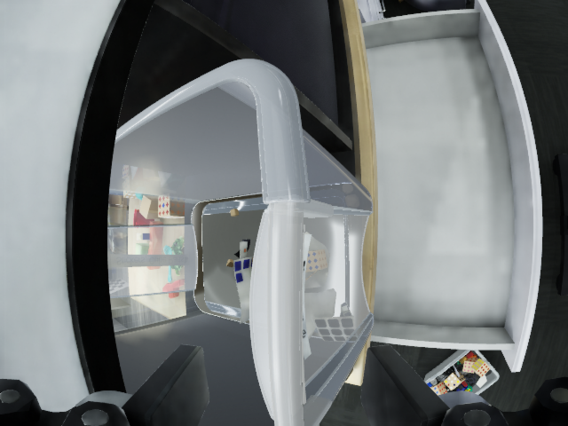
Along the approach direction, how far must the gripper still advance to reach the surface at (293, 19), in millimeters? 180 millimeters
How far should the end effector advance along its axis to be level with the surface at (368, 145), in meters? 0.326 meters
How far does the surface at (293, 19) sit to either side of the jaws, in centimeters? Right 1.2 centimeters
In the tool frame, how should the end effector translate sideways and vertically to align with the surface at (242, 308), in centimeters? Left 6.6 centimeters, down 7.8 centimeters
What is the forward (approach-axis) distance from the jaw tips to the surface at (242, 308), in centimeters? 33.1 centimeters
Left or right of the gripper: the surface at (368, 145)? Right
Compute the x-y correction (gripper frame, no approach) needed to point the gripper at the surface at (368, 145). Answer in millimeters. Right 141 millimeters, up 188 millimeters
